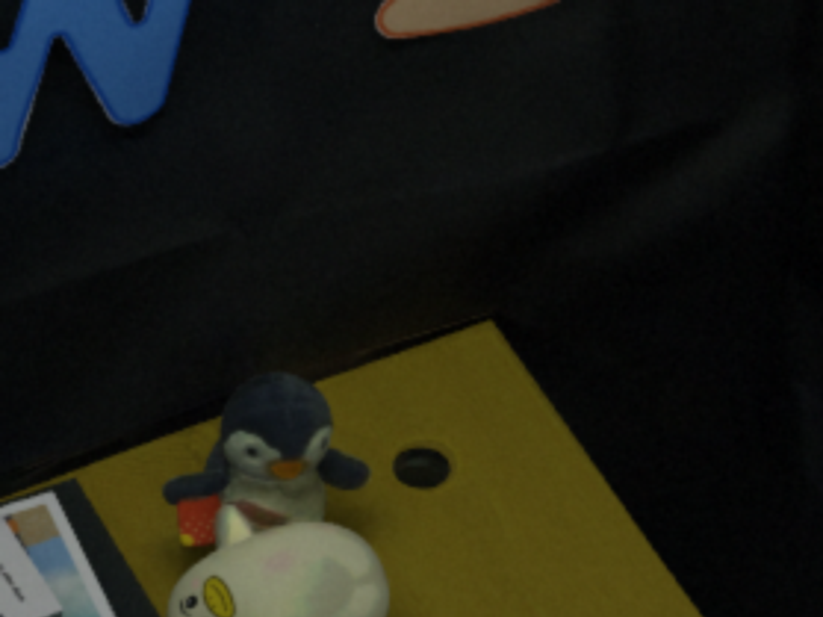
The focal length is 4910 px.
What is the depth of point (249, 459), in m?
4.520
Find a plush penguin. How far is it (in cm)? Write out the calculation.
Location: (296, 420)
Edge pixels: (177, 520), (332, 421)
Size in the image = √((332 − 177)² + (520 − 421)²) = 184 px
Real size ≈ 17.7 cm
Depth = focal length × real size / size in the image = 4910 × 17.7 / 184 = 472.3 cm
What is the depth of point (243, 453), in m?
4.518
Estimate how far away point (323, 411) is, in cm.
453.2
